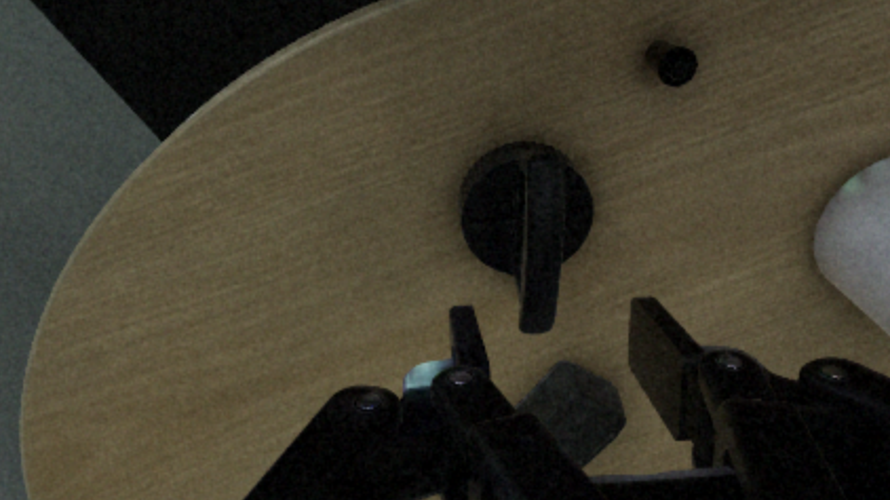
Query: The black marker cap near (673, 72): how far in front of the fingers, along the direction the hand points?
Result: 114 millimeters
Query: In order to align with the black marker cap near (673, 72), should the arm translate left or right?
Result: right
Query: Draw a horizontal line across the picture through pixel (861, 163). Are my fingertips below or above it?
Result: below
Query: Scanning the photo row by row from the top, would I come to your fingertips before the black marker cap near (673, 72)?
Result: no
